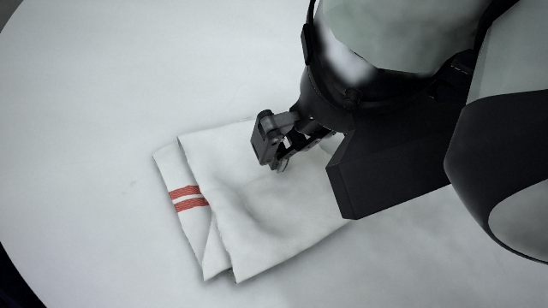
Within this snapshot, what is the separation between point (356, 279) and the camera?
43.6cm

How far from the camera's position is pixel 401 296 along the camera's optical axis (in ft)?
1.405

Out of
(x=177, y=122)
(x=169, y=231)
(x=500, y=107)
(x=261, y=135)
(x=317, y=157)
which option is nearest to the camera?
(x=500, y=107)

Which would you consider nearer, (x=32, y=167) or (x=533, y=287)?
(x=533, y=287)

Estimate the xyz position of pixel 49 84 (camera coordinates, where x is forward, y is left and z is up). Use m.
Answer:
(0.565, 0.272, 0.085)

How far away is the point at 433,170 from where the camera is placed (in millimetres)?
294

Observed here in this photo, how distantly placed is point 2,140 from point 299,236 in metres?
0.342

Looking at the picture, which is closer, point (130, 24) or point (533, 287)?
point (533, 287)

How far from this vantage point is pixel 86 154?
1.659 feet

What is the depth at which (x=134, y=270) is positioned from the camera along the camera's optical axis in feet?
1.413

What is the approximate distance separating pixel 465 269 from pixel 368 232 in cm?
9.7

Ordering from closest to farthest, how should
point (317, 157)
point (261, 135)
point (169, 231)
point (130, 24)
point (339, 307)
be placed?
point (261, 135) < point (339, 307) < point (169, 231) < point (317, 157) < point (130, 24)

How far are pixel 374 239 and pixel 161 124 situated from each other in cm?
26.8

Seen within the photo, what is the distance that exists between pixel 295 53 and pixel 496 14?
42.0cm

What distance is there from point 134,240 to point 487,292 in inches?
13.28

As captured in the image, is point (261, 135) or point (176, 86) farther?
point (176, 86)

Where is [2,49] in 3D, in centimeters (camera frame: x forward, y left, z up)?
(59.7, 34.8, 13.4)

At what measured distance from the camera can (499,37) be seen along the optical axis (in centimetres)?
20.1

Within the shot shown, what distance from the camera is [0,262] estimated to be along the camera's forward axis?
100.0 centimetres

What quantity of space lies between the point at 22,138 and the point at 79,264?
17.5 centimetres

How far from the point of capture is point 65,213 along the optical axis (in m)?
0.462

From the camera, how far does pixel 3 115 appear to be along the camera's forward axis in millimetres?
532

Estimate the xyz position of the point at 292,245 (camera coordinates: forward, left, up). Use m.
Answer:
(0.432, -0.017, -0.085)
